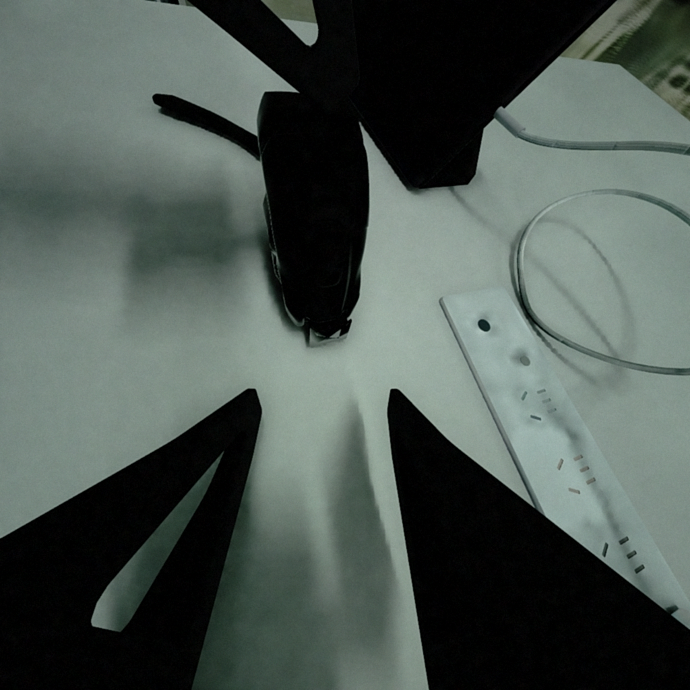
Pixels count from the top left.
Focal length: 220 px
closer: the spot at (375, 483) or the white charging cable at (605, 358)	The spot at (375, 483).
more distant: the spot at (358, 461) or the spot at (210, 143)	The spot at (210, 143).
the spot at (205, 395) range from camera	0.12 meters.
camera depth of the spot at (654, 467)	0.14 meters.
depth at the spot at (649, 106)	0.39 meters.
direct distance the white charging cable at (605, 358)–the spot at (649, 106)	0.61 meters.
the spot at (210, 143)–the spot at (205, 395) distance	0.22 meters.
